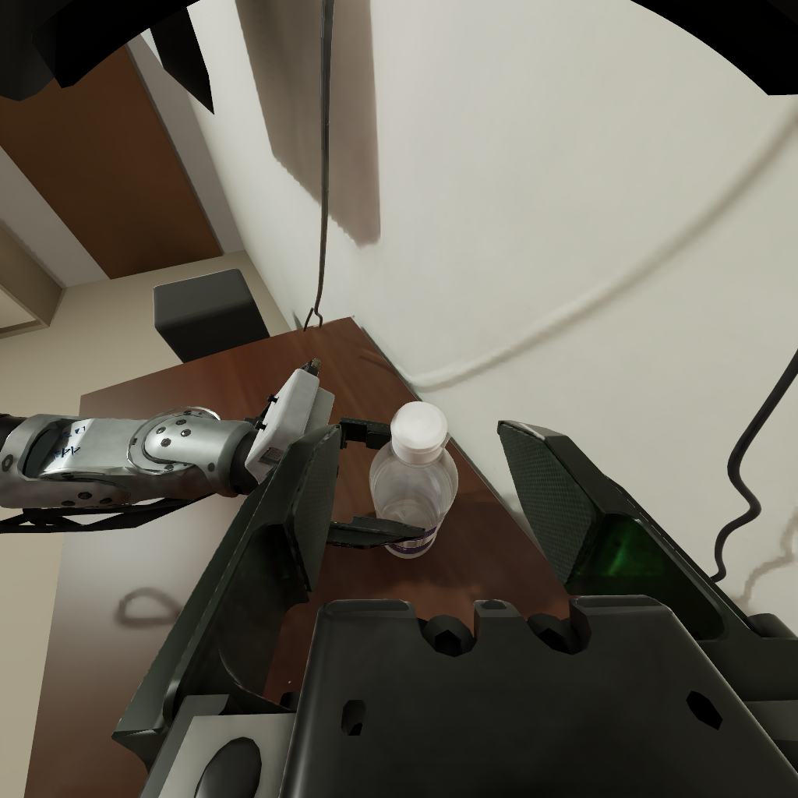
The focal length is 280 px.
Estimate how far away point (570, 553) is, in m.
0.064
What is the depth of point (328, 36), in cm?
11.5
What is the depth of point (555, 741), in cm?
2.0
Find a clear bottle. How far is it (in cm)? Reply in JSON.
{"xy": [393, 495], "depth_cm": 18.4}
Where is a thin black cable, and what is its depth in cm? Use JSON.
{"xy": [735, 472], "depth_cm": 10.9}
